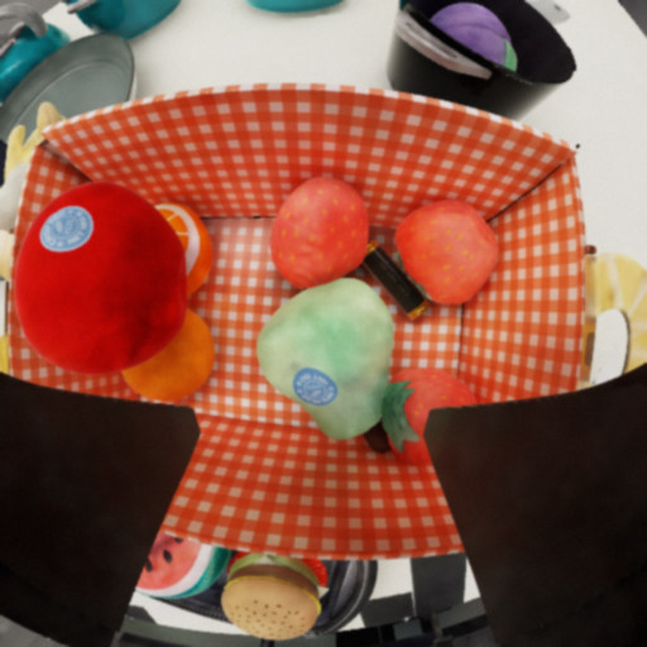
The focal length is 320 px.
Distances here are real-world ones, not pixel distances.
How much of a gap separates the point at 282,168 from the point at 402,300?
9.5 cm

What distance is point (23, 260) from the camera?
2.91 inches

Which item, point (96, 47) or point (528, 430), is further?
point (96, 47)

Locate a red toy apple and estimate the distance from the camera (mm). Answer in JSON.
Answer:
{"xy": [80, 244], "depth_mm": 82}

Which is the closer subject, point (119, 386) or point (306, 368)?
point (306, 368)

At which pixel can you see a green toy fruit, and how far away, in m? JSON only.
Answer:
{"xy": [306, 345], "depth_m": 0.128}

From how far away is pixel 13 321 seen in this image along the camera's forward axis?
0.10 m

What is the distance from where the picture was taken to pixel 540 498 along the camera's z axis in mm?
37

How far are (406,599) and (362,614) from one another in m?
0.04

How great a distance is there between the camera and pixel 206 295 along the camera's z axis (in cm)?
18.7

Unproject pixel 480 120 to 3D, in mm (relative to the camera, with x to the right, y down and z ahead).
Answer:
(61, -78, 94)

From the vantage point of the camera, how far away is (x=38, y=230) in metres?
0.08

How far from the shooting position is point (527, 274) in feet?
0.43

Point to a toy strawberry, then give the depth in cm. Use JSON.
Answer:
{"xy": [458, 260], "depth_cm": 13.9}

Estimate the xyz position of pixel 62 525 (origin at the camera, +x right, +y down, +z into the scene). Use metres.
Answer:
(-0.044, 0.034, 0.032)

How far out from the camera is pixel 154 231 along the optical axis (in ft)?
0.35

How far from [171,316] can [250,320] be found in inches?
3.00

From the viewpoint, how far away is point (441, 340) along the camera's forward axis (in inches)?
7.18

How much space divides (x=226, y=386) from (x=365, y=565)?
155 mm

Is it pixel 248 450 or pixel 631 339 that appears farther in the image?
pixel 248 450

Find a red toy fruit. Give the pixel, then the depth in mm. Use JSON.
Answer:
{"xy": [325, 230], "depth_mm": 135}
